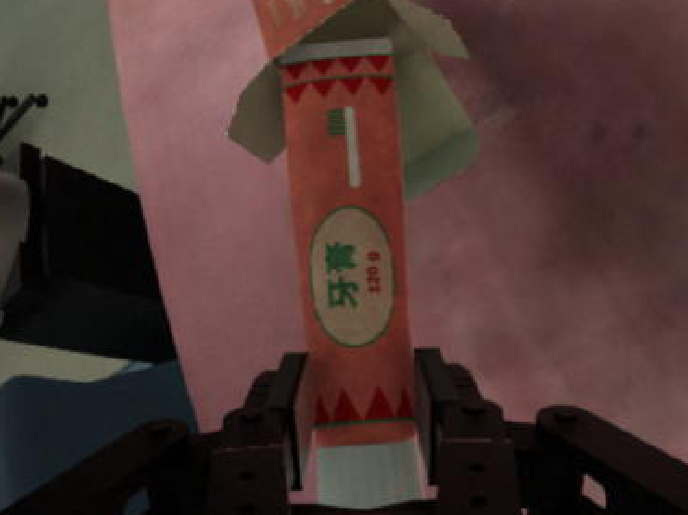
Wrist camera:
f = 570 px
- distance camera to the spot at (579, 443): 0.09m.
- farther item, the spot at (635, 188) vs the spot at (93, 308): The spot at (93, 308).
- point-to-point distance the spot at (93, 308)–the spot at (547, 202): 0.46m.
- distance between the spot at (193, 169) and the spot at (635, 188): 0.28m.
